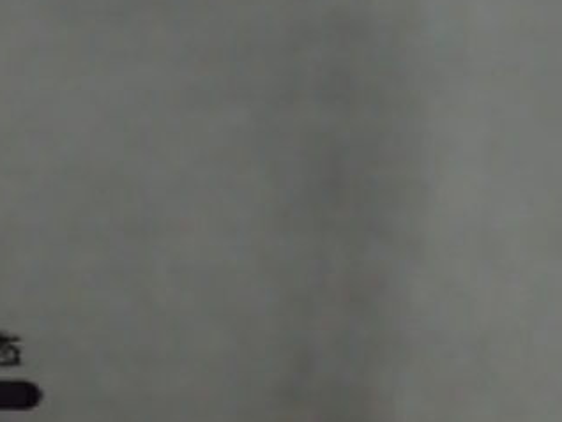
Let me know the depth of pixel (23,421). Reply in plain English. -> Its depth is about 81mm.
What's the camera depth reading for pixel (356,226)? Reply in plain English. -> It's about 79mm away.
How far is pixel (55,290) from where the picture was taken? Reply in plain English. -> Maybe 80mm.
